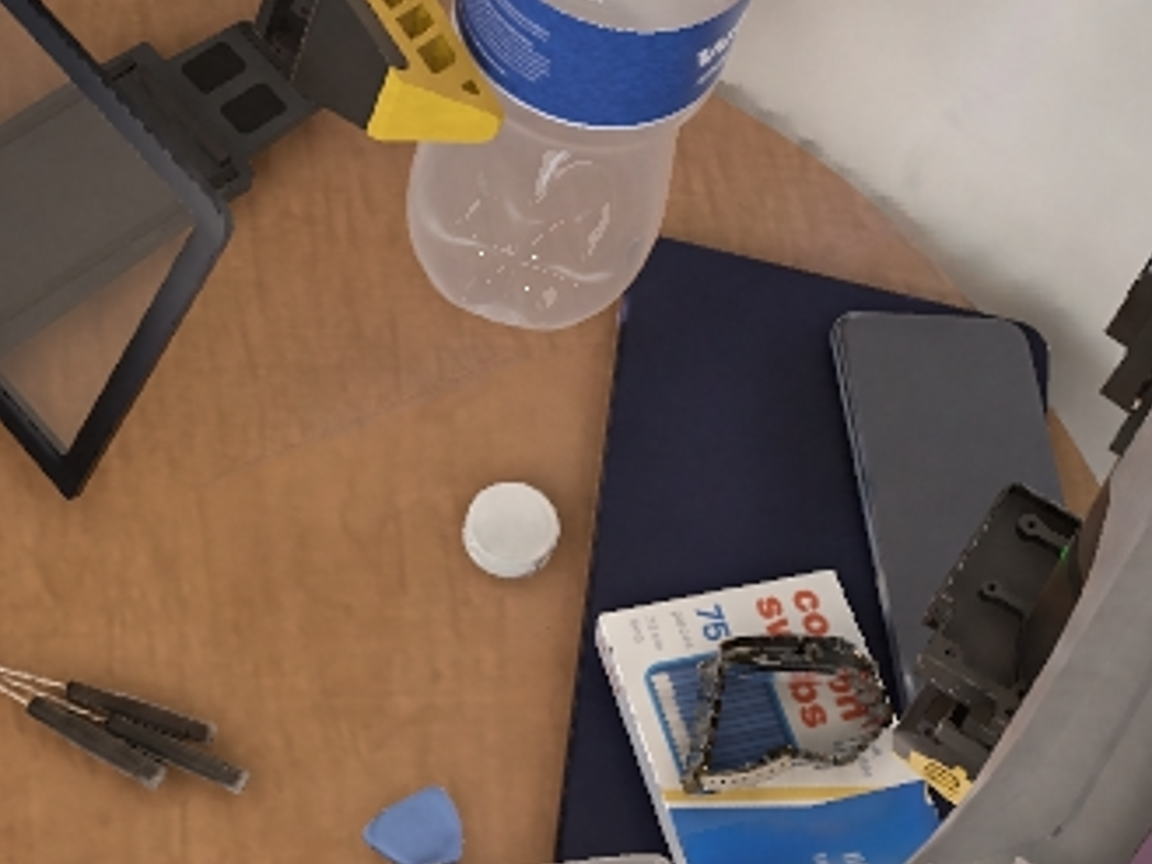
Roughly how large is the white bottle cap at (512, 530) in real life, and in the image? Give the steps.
Actual span ≈ 3.1 cm
Endpoints: (478, 496), (544, 563)
Span in pixels = √((544 − 478)² + (563 − 496)²) = 94 px
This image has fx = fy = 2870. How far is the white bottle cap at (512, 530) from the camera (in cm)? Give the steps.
Depth = focal length × actual span ÷ span in pixels = 2870 × 3.1 ÷ 94 = 94.6 cm
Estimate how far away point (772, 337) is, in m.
0.992
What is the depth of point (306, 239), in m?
0.998
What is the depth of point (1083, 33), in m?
0.919
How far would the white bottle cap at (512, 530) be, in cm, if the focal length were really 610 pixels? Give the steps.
Depth = focal length × actual span ÷ span in pixels = 610 × 3.1 ÷ 94 = 20.1 cm
